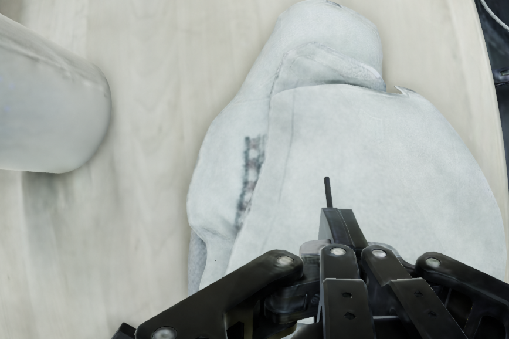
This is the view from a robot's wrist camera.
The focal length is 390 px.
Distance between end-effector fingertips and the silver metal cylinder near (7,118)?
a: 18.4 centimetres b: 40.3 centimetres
a
